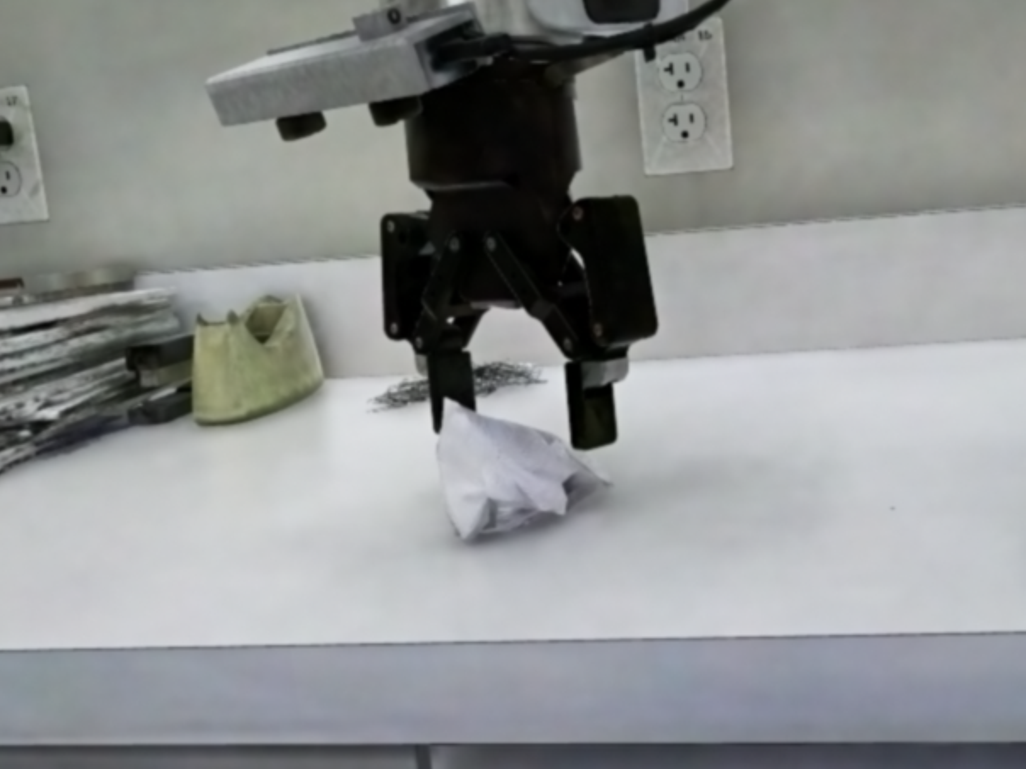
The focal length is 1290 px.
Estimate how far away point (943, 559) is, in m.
0.49
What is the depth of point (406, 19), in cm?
47.3
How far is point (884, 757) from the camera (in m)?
0.45
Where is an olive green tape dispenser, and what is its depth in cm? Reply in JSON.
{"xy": [219, 377], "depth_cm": 90.4}
